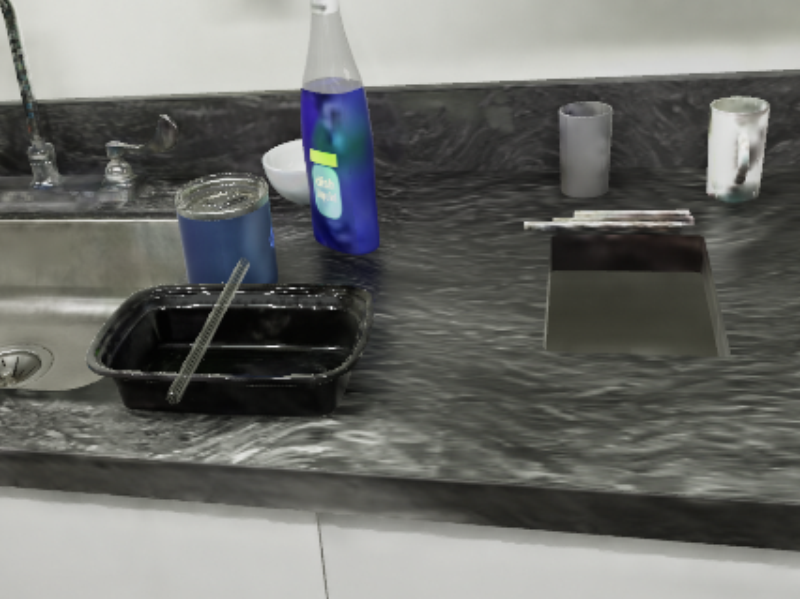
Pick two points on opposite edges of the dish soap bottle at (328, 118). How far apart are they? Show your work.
True size ≈ 7.1 cm
Endpoints: (300, 121), (369, 114)
Size in pixels = √((369 - 300)² + (121 - 114)²) = 69 px
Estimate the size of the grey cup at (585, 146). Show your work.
True size ≈ 10.6 cm
Endpoints: (585, 101), (585, 198)
Size in pixels = 198 - 101 = 97 px
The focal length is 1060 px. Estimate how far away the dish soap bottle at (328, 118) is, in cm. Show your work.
Depth = focal length · true size / size in pixels = 1060 · 7.1 / 69 = 109.1 cm
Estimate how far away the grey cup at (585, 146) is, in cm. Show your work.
Depth = focal length · true size / size in pixels = 1060 · 10.6 / 97 = 115.8 cm
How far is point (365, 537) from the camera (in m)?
0.796
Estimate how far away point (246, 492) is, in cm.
79.6
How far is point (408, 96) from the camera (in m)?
1.241
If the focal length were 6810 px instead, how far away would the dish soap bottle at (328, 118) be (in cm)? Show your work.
Depth = focal length · true size / size in pixels = 6810 · 7.1 / 69 = 700.7 cm
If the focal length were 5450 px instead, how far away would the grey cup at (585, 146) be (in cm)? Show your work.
Depth = focal length · true size / size in pixels = 5450 · 10.6 / 97 = 595.6 cm
